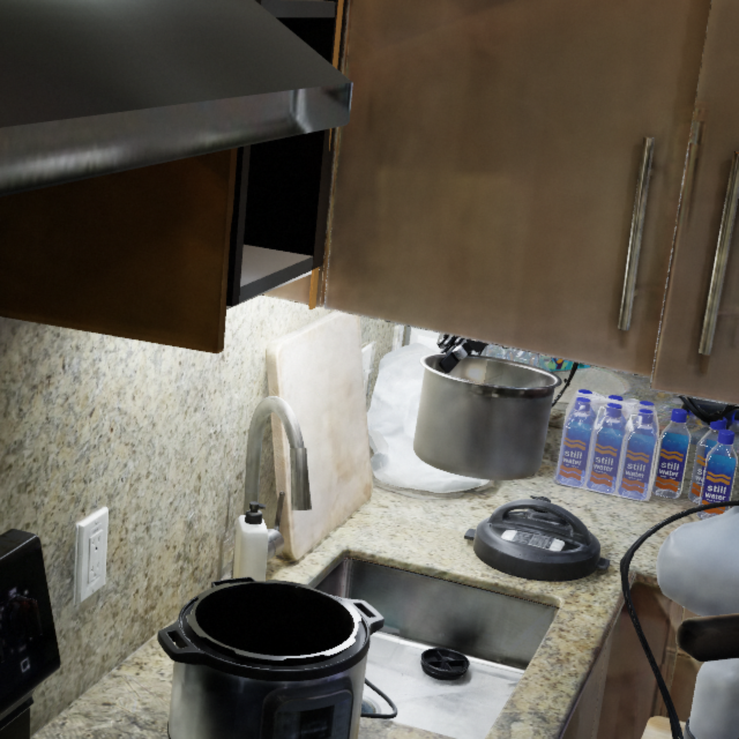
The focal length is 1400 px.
Q: Depth reading at the water bottle located at [724, 479] in centimetres?
A: Approximately 272 centimeters.
Q: Out of the spot at [255, 587] and the spot at [401, 577], which is closer in?
A: The spot at [255, 587].
Q: Depth to the spot at [565, 253], please. (Unit: centimetres)
A: Approximately 153 centimeters.
Q: What's the z-distance of the white soap bottle located at [244, 558] from the camera in centimetres?
A: Approximately 204 centimeters.
Q: how about the spot at [716, 428], is it farther than 100 centimeters from the camera
Reply YES or NO.
A: YES.
Q: depth of the spot at [484, 524]
(Unit: centimetres)
A: Approximately 249 centimeters.
Q: ok so the spot at [187, 685] and the spot at [522, 483], which one is further away from the camera in this shot
A: The spot at [522, 483].
